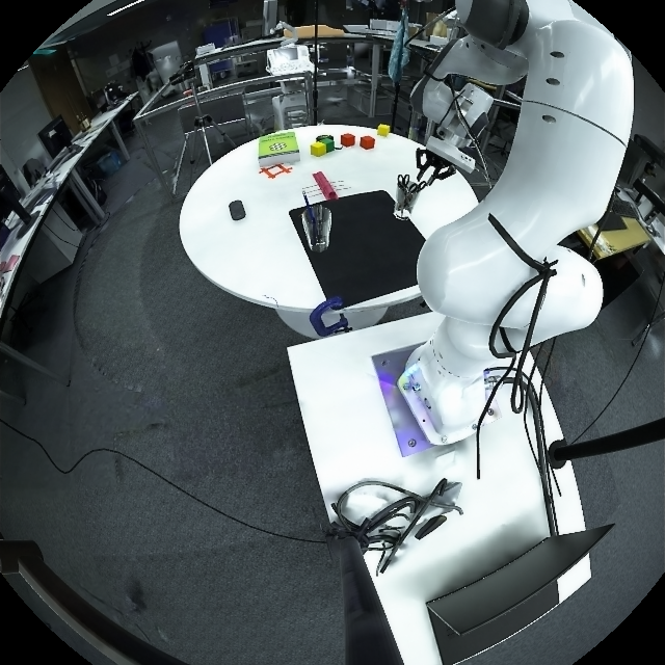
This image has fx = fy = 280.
Given the open laptop seen at <525, 582> and the green book seen at <273, 149>, the farther one from the lens is the green book.
Looking at the surface at <317, 162> and the glass seen at <401, 208>, what sits nearer the lens is the glass seen at <401, 208>.
The surface at <458, 381> lies at roughly 0.440 m from the camera.
